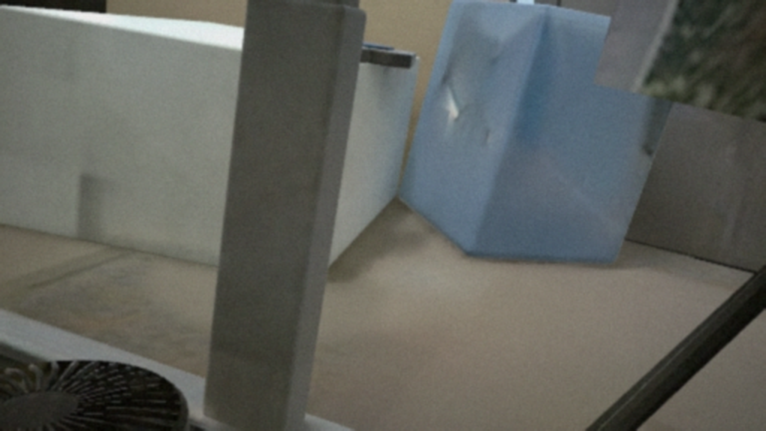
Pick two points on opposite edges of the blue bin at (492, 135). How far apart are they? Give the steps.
Real span ≈ 44.2 cm
Opposite edges: (505, 258), (574, 10)
Span in the image = √((574 - 505)² + (258 - 10)²) = 257 px
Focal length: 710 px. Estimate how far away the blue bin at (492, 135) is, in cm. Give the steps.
Depth = focal length × real span / span in the image = 710 × 44.2 / 257 = 122.1 cm
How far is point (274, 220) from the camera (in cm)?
55.4
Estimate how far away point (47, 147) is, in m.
1.026
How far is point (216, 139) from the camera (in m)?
0.996
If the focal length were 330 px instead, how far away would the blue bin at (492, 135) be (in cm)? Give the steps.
Depth = focal length × real span / span in the image = 330 × 44.2 / 257 = 56.8 cm
